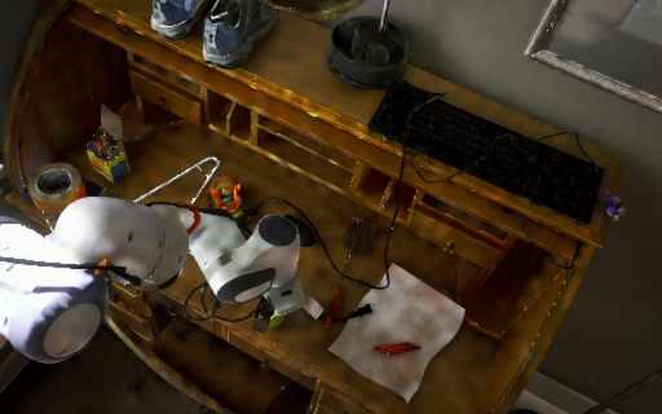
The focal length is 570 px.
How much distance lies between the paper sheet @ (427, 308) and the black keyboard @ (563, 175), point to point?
0.47 metres.

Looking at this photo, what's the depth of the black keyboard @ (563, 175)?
1.08 metres.

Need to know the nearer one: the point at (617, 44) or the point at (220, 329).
The point at (617, 44).

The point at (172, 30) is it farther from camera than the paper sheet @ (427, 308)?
No.

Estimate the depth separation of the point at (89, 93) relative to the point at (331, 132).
0.31 metres.

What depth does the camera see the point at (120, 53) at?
1.50 metres.

